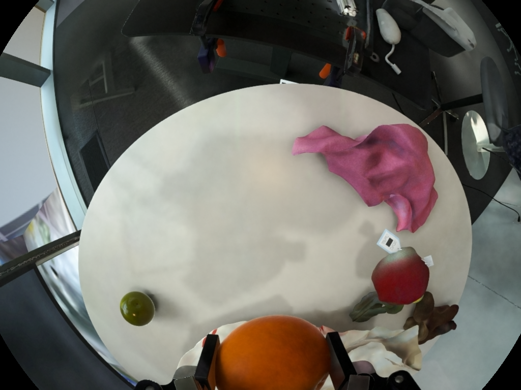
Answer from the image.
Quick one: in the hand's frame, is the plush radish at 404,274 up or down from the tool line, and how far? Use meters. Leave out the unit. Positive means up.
-0.014
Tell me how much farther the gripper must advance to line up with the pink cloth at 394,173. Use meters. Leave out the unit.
0.115
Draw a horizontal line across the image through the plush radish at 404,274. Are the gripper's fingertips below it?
Yes
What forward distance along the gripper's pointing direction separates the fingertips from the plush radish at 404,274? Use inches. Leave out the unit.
3.0
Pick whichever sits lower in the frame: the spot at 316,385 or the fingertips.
The spot at 316,385
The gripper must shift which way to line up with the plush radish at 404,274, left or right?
right
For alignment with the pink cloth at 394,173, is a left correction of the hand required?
No
